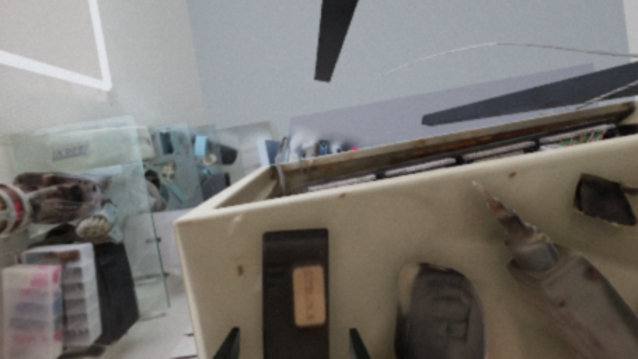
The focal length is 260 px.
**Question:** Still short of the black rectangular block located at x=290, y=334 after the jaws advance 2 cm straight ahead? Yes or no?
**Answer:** No

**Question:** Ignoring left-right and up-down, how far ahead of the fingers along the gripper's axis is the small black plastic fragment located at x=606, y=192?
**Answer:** 1.2 cm.

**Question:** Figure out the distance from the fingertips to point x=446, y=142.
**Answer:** Distance is 36.4 cm.

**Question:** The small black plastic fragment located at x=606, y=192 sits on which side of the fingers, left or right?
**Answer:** The small black plastic fragment located at x=606, y=192? right.

